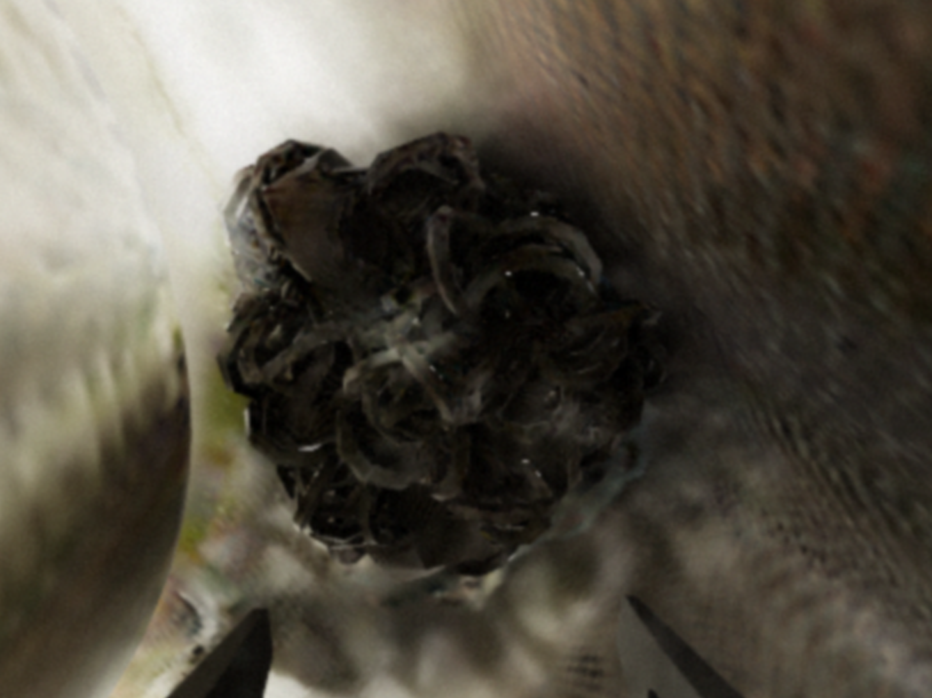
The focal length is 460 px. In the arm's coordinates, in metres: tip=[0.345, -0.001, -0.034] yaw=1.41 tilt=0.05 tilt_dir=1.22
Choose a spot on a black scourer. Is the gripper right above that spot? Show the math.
Black scourer: pixel (365, 397)
Where the gripper would land: (439, 533)
Error right in the picture ≈ -0.017 m
Error up in the picture ≈ 0.045 m
Picture right, in the arm's axes = (cos(yaw), sin(yaw)) = (cos(1.41), sin(1.41)) = (0.160, 0.987)
Picture up, in the arm's axes = (-sin(yaw), cos(yaw)) = (-0.987, 0.160)
Move = error right × picture right + error up × picture up = -0.017 × (0.160, 0.987) + 0.045 × (-0.987, 0.160) = (-0.047, -0.010) m
New position = tip + move = (0.345, -0.001) + (-0.047, -0.010) = (0.298, -0.011) m
Distance to move = √((-0.047)² + (-0.010)²) = 0.048 m
Lined up (within 0.02 m)? 0.048 ≥ 0.02, so no
